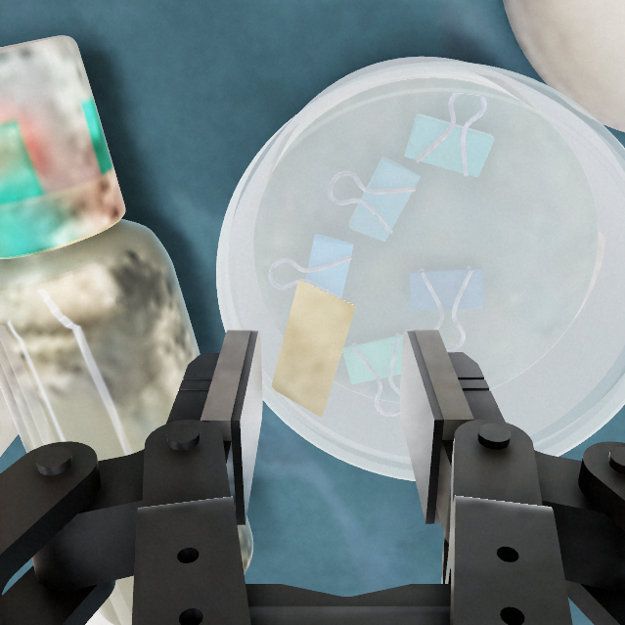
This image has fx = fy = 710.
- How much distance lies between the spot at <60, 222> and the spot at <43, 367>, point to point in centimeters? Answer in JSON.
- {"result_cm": 4.0}
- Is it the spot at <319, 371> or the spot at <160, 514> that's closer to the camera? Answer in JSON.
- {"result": "spot at <160, 514>"}
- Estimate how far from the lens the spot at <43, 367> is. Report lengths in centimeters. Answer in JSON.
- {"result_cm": 19.4}
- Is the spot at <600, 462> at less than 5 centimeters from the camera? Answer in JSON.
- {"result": false}
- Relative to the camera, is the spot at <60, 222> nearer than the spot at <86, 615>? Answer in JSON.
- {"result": false}
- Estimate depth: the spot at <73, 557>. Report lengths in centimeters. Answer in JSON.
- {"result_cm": 10.6}
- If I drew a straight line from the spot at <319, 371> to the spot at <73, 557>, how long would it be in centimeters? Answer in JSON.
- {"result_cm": 8.5}
